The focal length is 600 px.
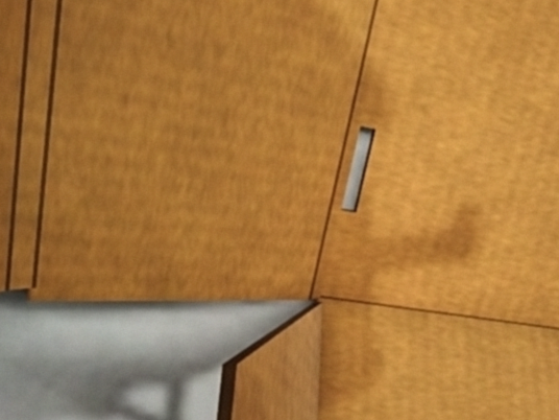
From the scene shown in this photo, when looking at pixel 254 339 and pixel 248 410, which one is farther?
pixel 254 339

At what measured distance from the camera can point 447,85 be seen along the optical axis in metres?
0.17

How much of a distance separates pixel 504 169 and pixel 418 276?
42 mm

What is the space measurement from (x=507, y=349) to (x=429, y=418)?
0.04 meters

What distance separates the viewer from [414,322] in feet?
0.62

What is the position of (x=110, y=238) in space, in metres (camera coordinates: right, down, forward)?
(-0.041, 0.007, 0.153)

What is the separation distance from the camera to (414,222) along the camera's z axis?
0.18m

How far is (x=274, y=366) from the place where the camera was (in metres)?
0.12

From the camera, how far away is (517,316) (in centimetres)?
19.5

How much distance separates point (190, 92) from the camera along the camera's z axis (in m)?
0.15

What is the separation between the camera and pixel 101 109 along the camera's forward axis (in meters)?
0.14

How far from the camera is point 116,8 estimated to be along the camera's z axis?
14.0 cm

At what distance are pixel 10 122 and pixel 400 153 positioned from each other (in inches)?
3.97

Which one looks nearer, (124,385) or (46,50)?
(46,50)

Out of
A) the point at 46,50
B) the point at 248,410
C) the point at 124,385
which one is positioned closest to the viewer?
the point at 248,410

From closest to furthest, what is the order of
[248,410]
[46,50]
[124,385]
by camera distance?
1. [248,410]
2. [46,50]
3. [124,385]

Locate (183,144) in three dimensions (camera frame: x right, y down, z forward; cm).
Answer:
(-2.3, -1.6, 15.4)

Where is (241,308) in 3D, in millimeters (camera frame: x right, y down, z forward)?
(-11, 31, 186)

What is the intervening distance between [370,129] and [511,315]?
0.262 feet

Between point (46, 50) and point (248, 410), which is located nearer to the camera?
point (248, 410)

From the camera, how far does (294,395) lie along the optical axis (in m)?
0.14

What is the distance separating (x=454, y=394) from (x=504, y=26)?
110 mm

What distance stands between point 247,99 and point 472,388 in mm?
111
